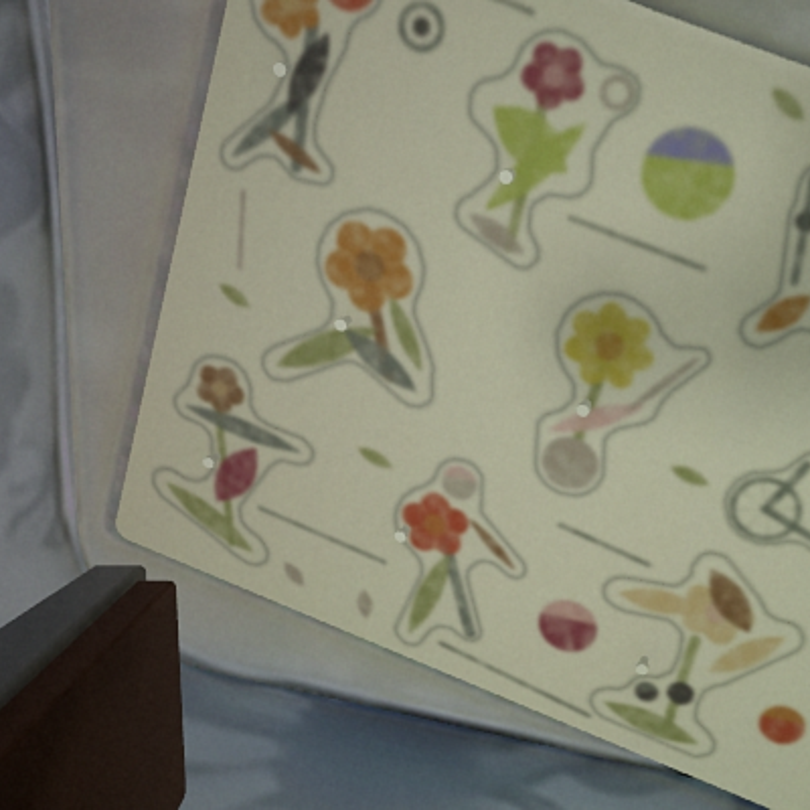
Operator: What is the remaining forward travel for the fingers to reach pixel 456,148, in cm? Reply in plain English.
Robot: Roughly 23.4 centimetres.
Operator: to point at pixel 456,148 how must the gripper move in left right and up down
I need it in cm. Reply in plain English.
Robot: Roughly 2.6 centimetres left and 6.2 centimetres up.
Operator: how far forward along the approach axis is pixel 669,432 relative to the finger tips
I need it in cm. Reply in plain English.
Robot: 23.7 centimetres along the approach axis.
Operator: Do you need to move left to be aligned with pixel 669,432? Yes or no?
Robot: No
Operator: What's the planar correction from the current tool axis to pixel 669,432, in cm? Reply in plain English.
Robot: Move the gripper 3.8 centimetres right and 2.3 centimetres down.
